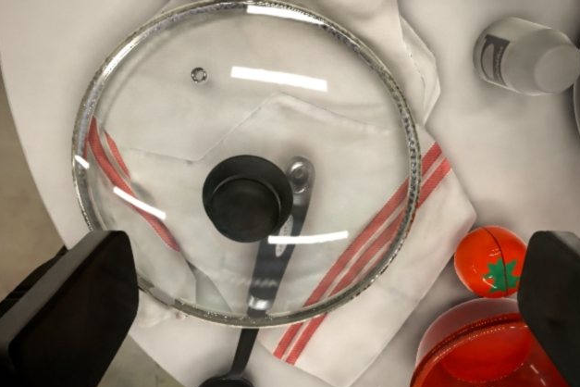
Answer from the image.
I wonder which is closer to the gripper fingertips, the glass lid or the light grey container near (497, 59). glass lid
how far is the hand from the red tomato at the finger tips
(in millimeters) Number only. 271
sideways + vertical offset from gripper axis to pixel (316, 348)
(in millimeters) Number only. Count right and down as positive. 3, 242
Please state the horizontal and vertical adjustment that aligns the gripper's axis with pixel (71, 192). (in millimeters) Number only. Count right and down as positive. -191, 78
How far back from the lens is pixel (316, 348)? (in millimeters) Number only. 414
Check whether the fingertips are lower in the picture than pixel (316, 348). no
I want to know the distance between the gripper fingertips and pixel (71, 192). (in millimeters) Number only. 302
